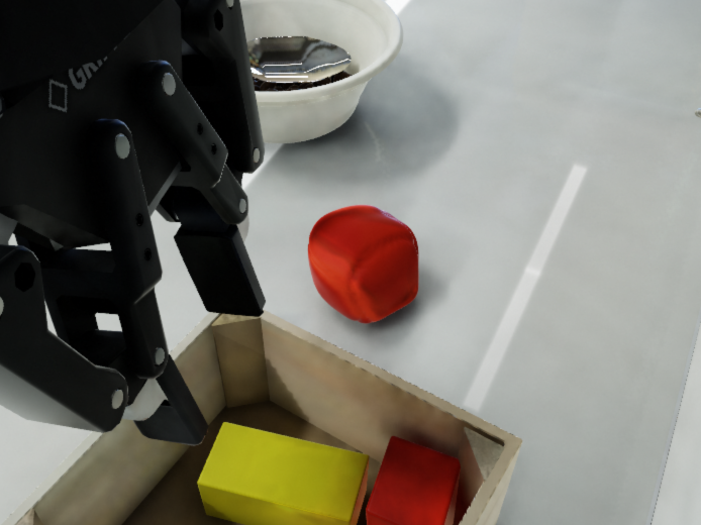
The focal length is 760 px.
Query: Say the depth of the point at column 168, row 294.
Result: Around 39.9 cm.
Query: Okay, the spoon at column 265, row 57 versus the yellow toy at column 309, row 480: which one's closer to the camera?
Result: The yellow toy.
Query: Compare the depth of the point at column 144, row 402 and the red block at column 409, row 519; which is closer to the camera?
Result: The point at column 144, row 402.
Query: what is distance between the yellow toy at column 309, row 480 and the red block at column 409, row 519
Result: Around 4.2 cm.
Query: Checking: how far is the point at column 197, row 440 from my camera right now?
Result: Around 22.5 cm.
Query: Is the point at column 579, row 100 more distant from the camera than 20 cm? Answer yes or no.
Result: Yes.
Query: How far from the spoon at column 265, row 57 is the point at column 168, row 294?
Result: Around 19.3 cm.
